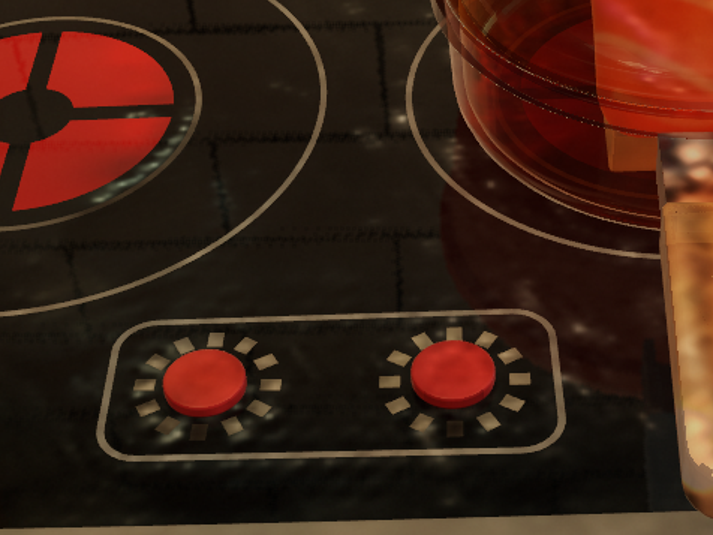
| front-most of the surface at <519, 499>, the surface at <406, 251> | the surface at <519, 499> |
| depth to the surface at <99, 155> | 28.5 cm |
| distance from the surface at <408, 297> to the surface at <196, 47> | 8.2 cm |
